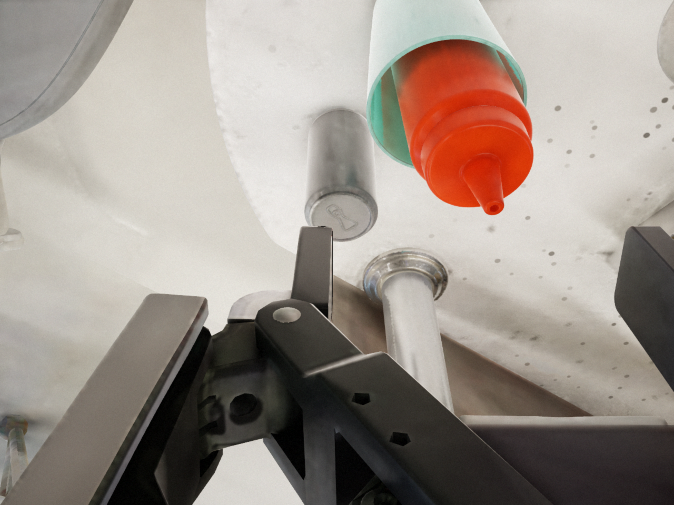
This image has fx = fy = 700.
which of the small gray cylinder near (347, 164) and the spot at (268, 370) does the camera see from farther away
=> The small gray cylinder near (347, 164)
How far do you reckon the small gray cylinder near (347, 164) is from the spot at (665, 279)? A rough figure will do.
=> 14 cm
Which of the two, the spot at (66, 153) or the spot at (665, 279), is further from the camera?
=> The spot at (66, 153)
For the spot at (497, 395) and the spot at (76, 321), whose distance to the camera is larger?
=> The spot at (76, 321)
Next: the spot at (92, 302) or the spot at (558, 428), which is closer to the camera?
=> The spot at (558, 428)
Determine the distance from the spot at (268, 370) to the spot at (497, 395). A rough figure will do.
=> 29 cm
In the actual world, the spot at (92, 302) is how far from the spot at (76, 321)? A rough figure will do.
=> 6 cm
